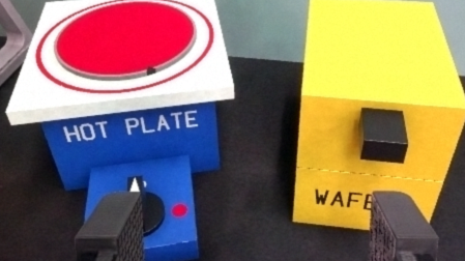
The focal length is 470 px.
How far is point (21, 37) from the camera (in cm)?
50.9
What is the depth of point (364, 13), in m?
0.356
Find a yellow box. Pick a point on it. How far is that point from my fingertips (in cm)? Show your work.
Where the fingertips would meet: at (256, 238), depth ≈ 10.0 cm
Yellow box: at (361, 133), depth ≈ 26.9 cm
Ahead = object depth - fingertip depth = 26.9 - 10.0 = 16.9 cm
Right of the fingertips ≈ 6.0 cm
Down from the fingertips ≈ 0.2 cm
Distance = √(ahead² + right² + down²) = √(16.9² + 6.0² + 0.2²) = 17.9 cm
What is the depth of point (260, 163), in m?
0.401
